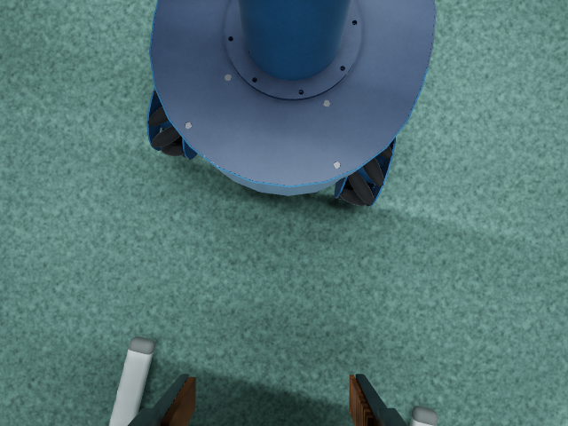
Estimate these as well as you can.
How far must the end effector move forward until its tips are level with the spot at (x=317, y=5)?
285 mm
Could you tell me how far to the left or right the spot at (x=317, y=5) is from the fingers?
right 46 mm
